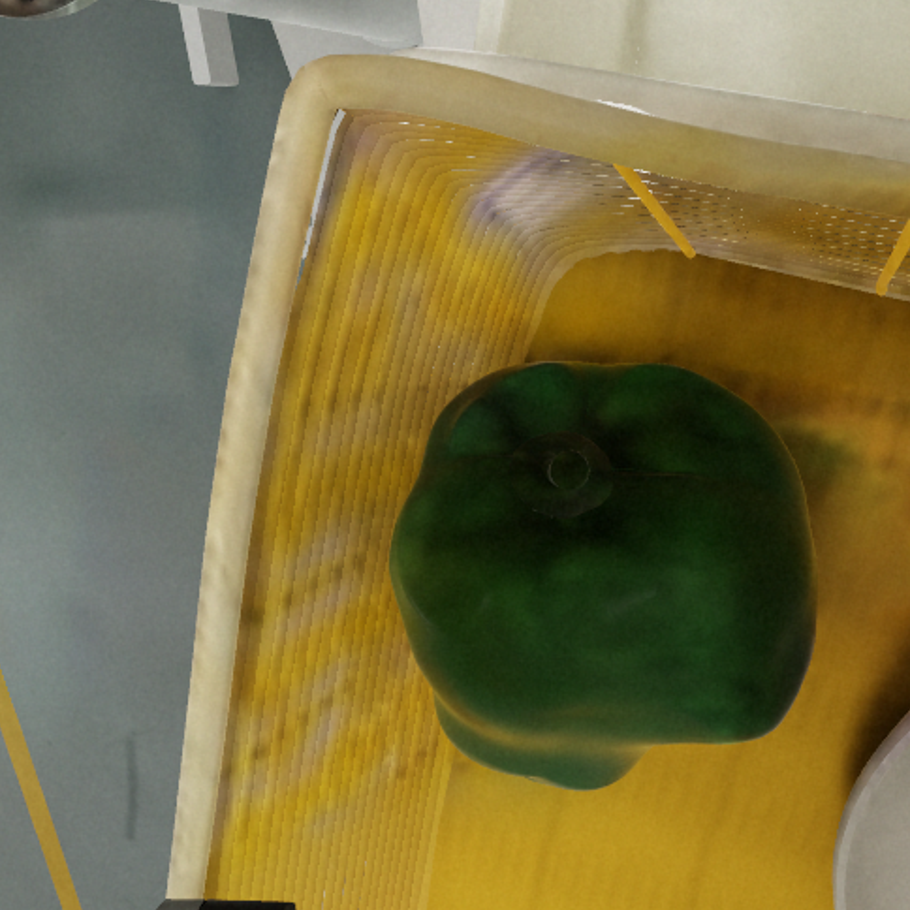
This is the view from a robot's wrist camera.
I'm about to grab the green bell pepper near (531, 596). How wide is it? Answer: 7.5cm wide.
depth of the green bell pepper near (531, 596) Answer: Approximately 13.4cm.
